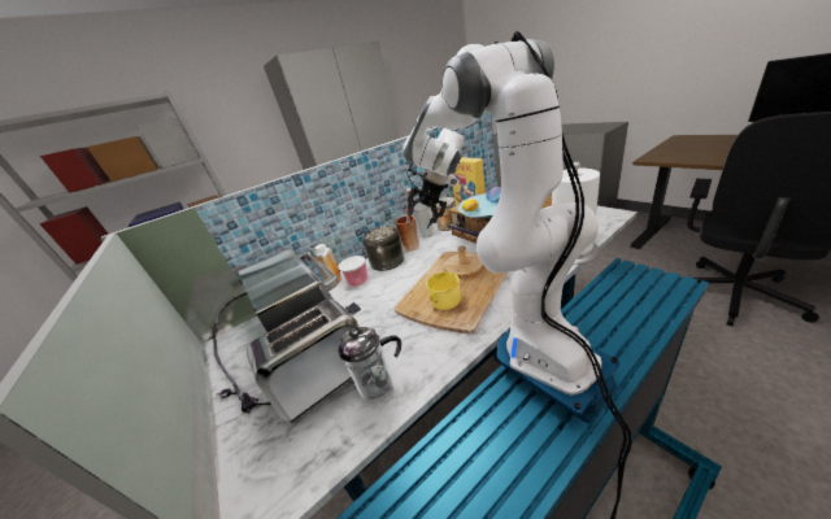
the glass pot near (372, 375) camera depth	27.8 in
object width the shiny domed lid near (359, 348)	3.9 in
